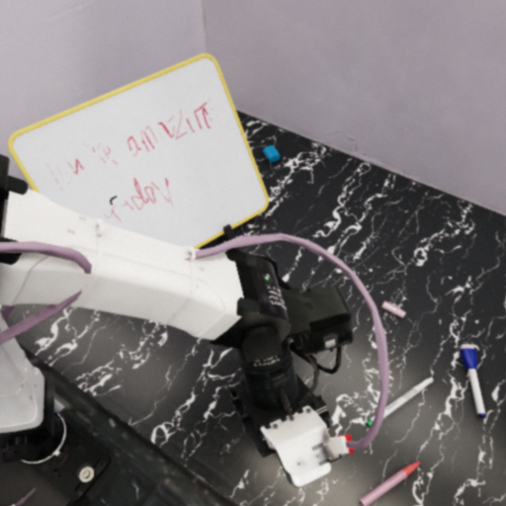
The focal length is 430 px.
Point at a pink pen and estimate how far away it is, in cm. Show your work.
Position in the image: (393, 482)
Edges: (360, 504), (418, 462)
Apparent span = √((418 − 360)² + (504 − 462)²) = 72 px
Real span ≈ 10.0 cm
Distance from the camera = focal length × real span / apparent span = 430 × 10.0 / 72 = 59.7 cm
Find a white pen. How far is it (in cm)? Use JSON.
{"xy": [389, 410], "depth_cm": 62.2}
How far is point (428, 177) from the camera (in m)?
0.855
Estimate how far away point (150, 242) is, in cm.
32.1
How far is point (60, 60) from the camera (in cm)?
68.6
